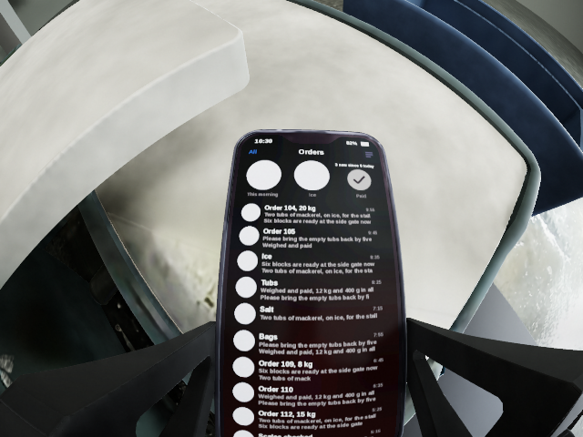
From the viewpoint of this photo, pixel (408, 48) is 247 mm away.
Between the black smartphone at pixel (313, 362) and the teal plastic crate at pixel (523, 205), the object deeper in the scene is the teal plastic crate.
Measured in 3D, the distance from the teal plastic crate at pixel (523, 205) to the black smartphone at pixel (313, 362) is 246 mm.
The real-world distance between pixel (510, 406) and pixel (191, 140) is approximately 247 mm.
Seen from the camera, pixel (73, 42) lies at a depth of 121 mm.
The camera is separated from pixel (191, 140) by 208 mm.
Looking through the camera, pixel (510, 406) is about 31 mm away.
